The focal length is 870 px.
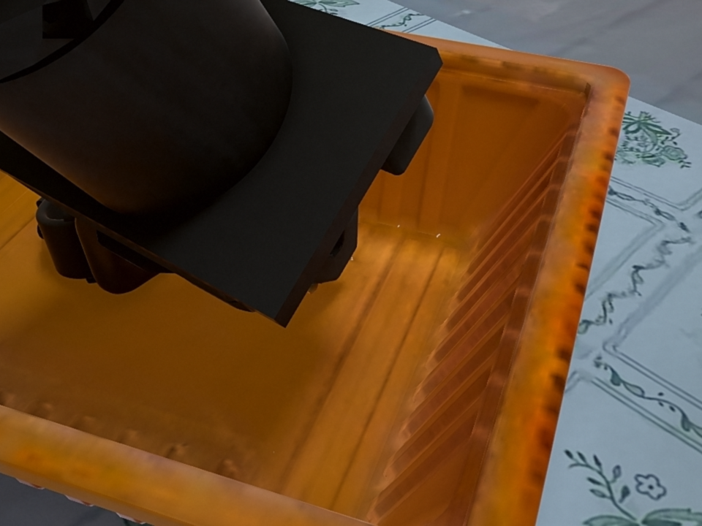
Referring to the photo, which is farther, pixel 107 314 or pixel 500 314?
pixel 107 314

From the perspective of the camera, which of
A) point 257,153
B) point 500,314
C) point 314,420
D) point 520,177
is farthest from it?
point 520,177

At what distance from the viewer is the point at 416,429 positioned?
239 millimetres

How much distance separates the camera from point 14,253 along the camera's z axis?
0.308m

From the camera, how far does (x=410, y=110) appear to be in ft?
0.592

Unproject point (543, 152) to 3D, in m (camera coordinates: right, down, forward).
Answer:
(0.064, -0.037, 0.290)

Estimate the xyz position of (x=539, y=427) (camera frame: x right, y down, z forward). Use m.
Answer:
(0.037, 0.032, 0.173)

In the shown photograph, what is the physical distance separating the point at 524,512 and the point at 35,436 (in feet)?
0.308

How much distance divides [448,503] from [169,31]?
0.334ft

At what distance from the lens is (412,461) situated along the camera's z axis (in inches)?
8.78

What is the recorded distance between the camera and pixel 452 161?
12.29 inches

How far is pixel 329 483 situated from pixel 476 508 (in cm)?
8.5

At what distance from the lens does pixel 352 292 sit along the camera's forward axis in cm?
29.6

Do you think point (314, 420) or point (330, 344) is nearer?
point (314, 420)

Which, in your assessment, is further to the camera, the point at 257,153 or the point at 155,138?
the point at 257,153

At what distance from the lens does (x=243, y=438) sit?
9.70 inches

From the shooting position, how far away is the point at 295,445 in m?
0.246

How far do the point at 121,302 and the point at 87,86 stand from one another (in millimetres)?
155

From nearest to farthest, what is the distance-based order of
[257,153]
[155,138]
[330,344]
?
[155,138] < [257,153] < [330,344]

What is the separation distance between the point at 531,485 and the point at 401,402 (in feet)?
0.324

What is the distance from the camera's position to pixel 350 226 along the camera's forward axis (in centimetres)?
26.7

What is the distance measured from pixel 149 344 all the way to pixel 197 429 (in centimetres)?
3.9

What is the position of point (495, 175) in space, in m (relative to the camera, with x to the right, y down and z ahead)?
(0.051, -0.031, 0.307)
